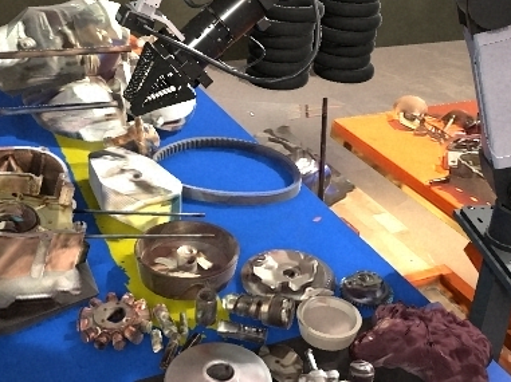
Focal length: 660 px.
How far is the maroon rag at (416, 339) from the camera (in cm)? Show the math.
Real size ~ 15.0 cm
Opposite edges: (357, 336), (491, 345)
Size in pixels = sqrt((491 - 357)**2 + (345 - 336)**2) = 134 px
Depth = focal length * real size / size in pixels = 660 * 15.0 / 134 = 73.9 cm
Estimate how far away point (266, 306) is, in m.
0.779
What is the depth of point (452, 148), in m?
1.713
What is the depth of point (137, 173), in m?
1.028
